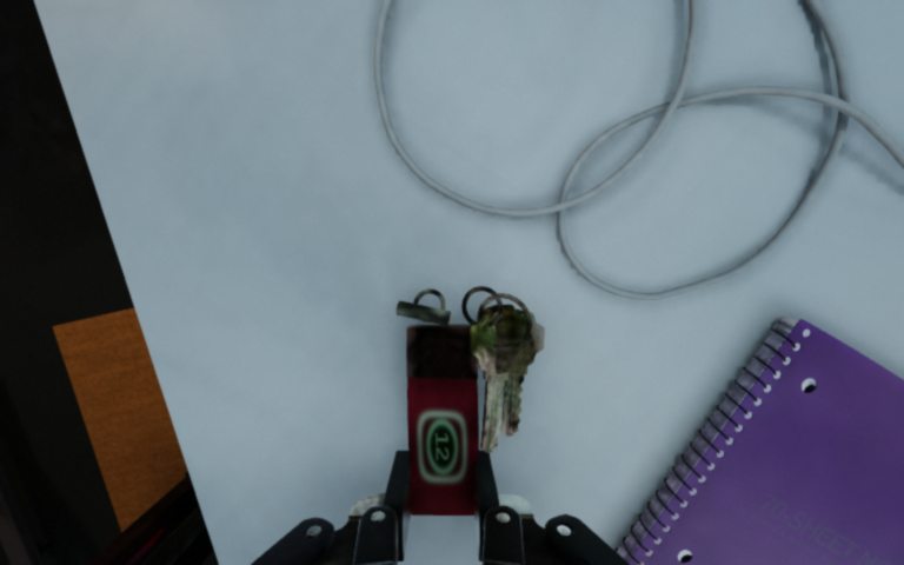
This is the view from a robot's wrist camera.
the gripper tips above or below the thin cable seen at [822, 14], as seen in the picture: below
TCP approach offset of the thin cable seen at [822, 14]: 2.6 cm
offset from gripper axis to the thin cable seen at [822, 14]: right 17.6 cm, up 20.8 cm
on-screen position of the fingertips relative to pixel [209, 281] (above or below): below
